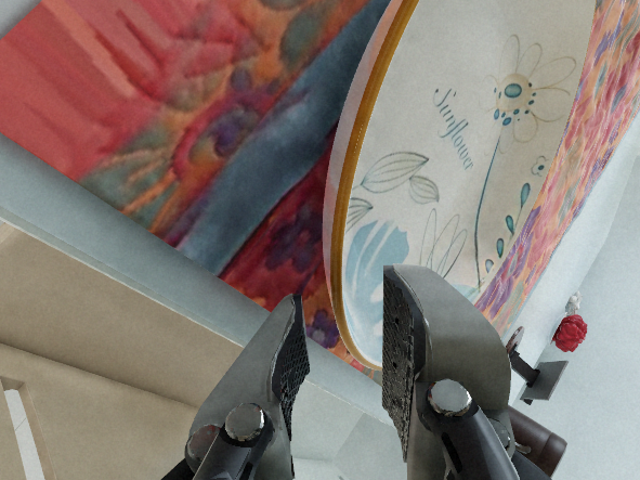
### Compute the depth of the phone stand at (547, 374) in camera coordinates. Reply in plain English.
Estimated at 0.632 m.

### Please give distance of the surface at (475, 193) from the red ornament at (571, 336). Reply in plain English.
About 1.014 m.

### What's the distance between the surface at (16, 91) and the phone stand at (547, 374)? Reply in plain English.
Estimated: 0.738 m.

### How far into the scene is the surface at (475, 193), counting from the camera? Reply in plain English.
Around 0.245 m.

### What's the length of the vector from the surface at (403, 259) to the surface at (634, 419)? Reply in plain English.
Roughly 1.191 m.

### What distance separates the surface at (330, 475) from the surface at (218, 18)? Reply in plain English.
Straight line: 1.094 m.

